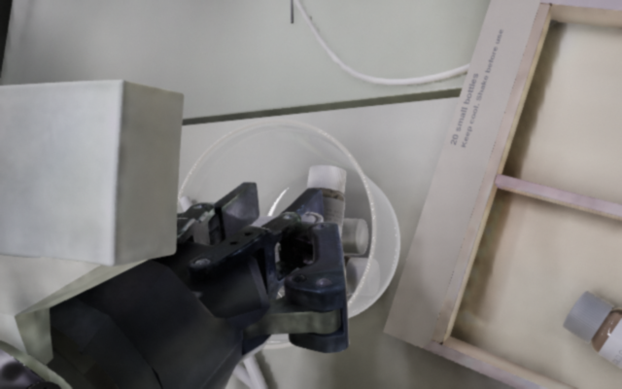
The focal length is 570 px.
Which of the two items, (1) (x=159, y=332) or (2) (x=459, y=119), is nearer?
(1) (x=159, y=332)

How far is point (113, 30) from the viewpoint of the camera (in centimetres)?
48.3

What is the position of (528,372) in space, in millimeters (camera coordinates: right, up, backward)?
(106, -87, -278)

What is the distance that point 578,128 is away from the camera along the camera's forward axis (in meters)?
0.297

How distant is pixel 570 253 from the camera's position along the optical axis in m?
0.289

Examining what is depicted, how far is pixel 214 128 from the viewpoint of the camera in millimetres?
413

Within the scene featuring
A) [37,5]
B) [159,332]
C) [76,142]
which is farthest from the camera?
[37,5]

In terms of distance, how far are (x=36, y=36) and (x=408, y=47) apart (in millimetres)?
369

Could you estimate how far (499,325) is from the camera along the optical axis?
299 mm

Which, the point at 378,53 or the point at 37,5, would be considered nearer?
the point at 378,53

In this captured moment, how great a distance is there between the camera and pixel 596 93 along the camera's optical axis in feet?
0.970

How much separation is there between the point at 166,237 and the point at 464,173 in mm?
206

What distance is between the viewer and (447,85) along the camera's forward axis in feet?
1.103

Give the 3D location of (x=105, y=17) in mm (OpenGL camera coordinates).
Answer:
(-178, 153, -491)

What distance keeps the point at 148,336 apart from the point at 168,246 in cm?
5.4

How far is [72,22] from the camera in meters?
0.510

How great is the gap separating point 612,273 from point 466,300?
7.2 centimetres

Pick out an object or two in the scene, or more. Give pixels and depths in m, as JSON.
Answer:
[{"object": "small bottle", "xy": [604, 326], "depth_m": 0.256}]
